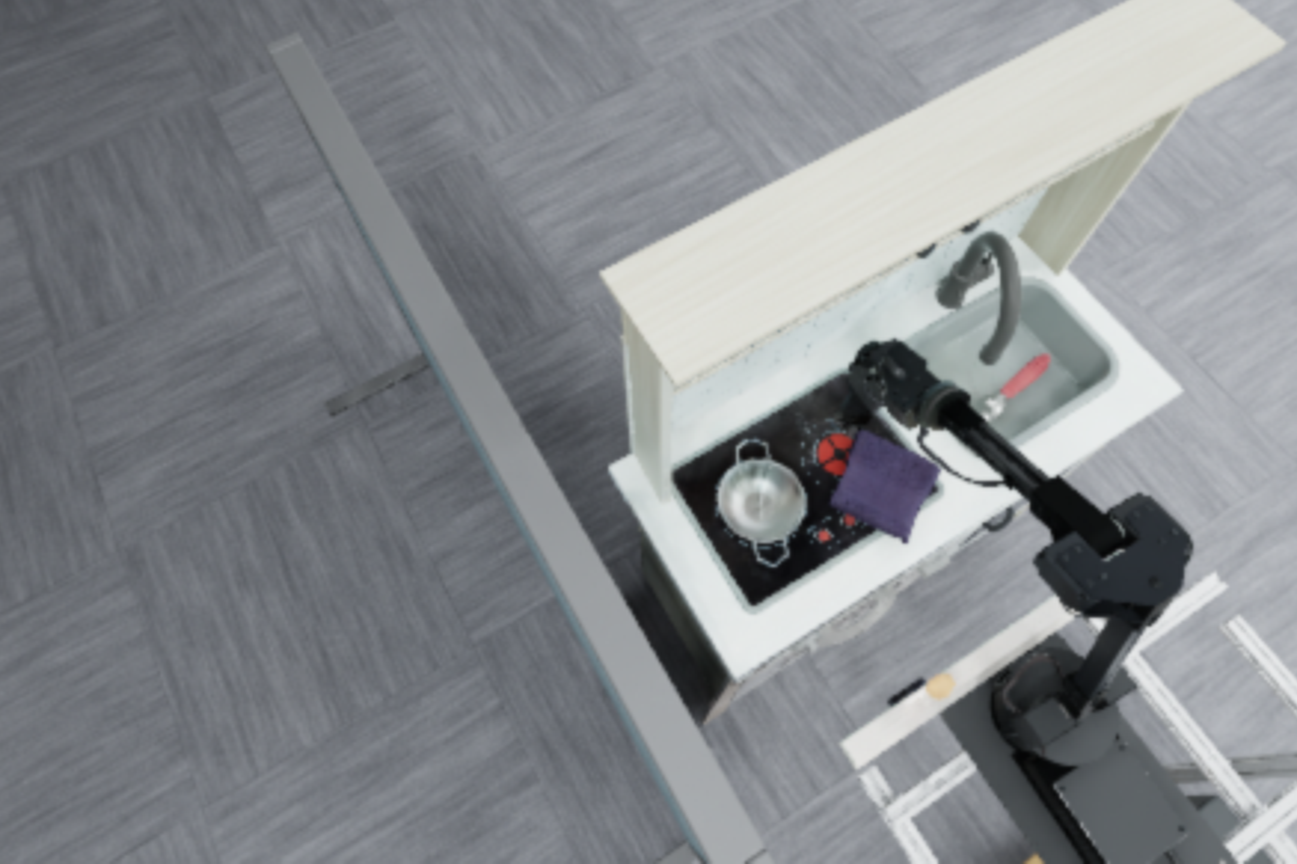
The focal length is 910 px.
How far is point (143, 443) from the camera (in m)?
1.82
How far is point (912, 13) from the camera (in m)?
2.31
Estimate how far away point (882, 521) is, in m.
1.03
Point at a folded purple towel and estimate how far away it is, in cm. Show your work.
Pixel: (885, 467)
Edges: (846, 467), (922, 503)
Apparent span = √((922 − 846)² + (503 − 467)²) = 84 px
Physical span ≈ 9.4 cm
Depth = focal length × physical span / apparent span = 910 × 9.4 / 84 = 101.8 cm
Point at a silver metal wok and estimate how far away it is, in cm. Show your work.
Pixel: (749, 494)
Edges: (732, 528), (792, 473)
Apparent span = √((792 − 732)² + (528 − 473)²) = 81 px
Physical span ≈ 9.4 cm
Depth = focal length × physical span / apparent span = 910 × 9.4 / 81 = 105.6 cm
